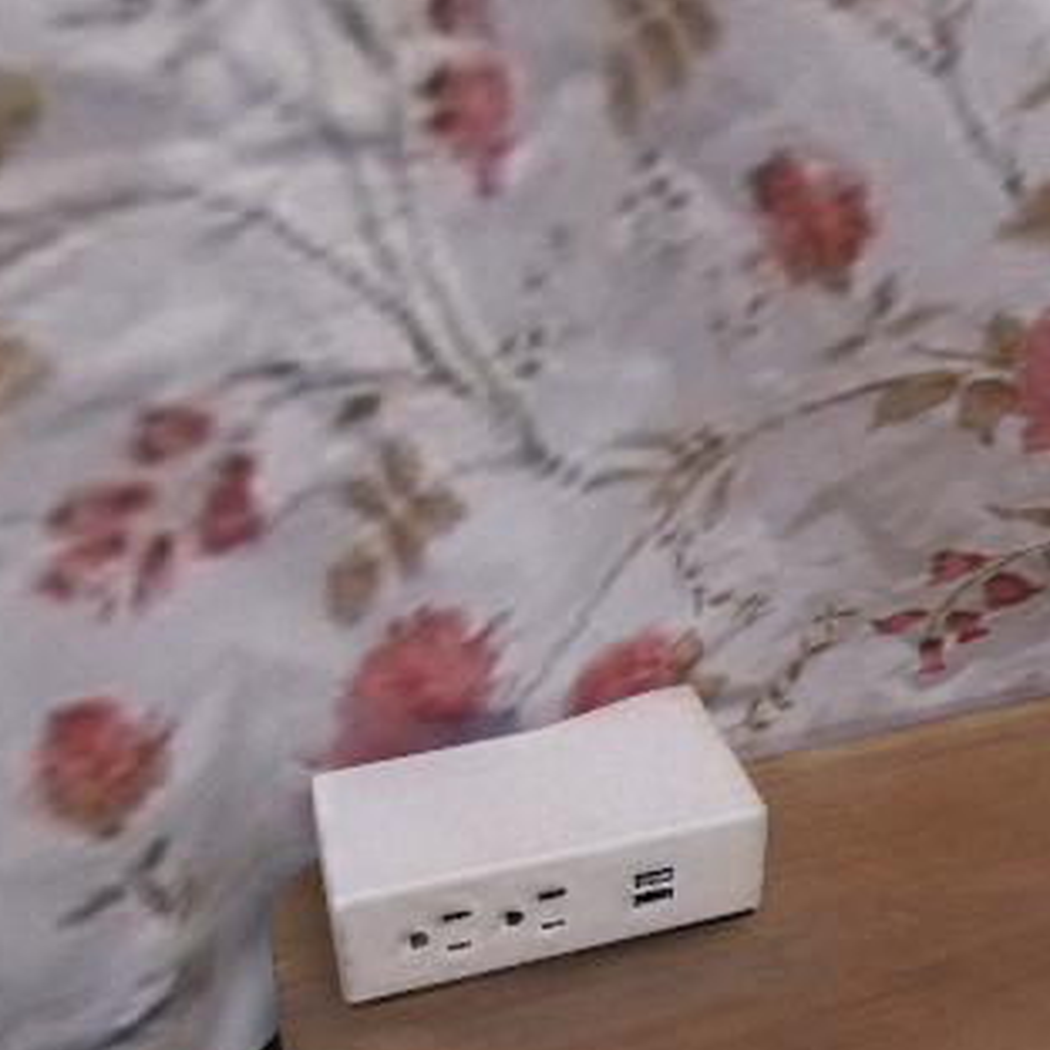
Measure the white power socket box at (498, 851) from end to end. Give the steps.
Actual size ≈ 13.8 cm
Endpoints: (326, 893), (754, 790)
Size in pixels = √((754 - 326)² + (893 - 790)²) = 440 px
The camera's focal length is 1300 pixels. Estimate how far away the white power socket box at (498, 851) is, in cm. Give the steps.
Depth = focal length × actual size / size in pixels = 1300 × 13.8 / 440 = 40.8 cm
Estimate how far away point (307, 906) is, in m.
0.442
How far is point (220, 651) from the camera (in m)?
0.372
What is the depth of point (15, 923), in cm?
38.3
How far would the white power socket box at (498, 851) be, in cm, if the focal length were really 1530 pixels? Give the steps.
Depth = focal length × actual size / size in pixels = 1530 × 13.8 / 440 = 48.0 cm
